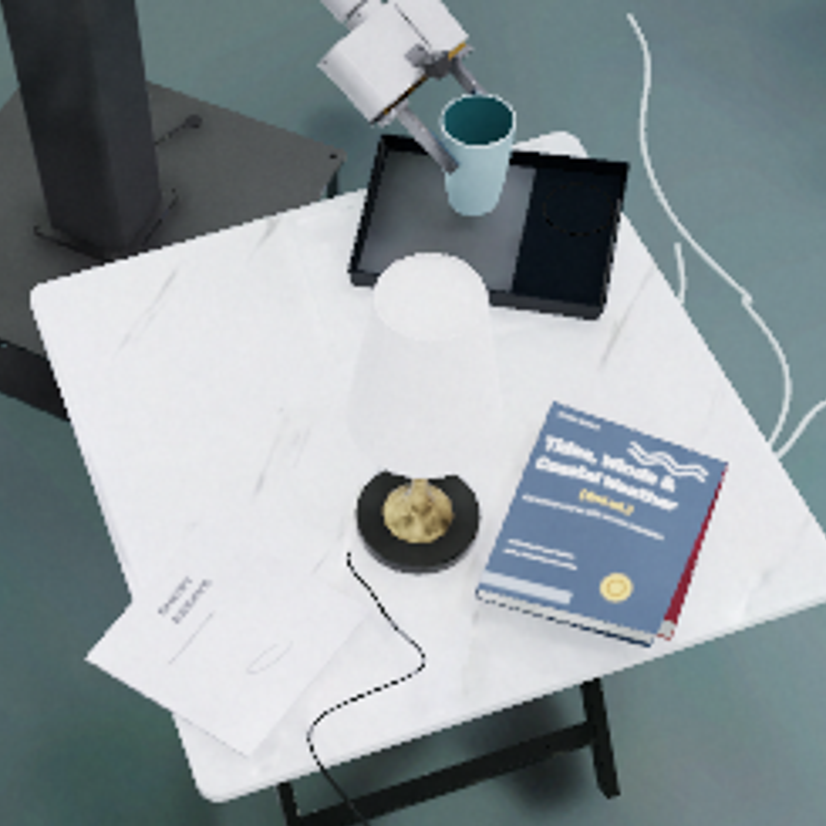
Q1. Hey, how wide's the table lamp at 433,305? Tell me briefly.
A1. Width-wise, the table lamp at 433,305 comes in at 0.15 m.

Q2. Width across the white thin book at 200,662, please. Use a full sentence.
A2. From the image, the width of the white thin book at 200,662 is estimated at 0.21 m.

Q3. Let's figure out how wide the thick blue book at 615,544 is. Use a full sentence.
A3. The thick blue book at 615,544 has a width of 0.18 m.

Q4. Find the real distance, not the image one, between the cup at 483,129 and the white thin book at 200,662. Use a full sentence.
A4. The distance separating the cup at 483,129 and the white thin book at 200,662 is roughly 0.71 m.

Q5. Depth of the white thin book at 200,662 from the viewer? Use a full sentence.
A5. The scene depth at the white thin book at 200,662 is 1.78 m.

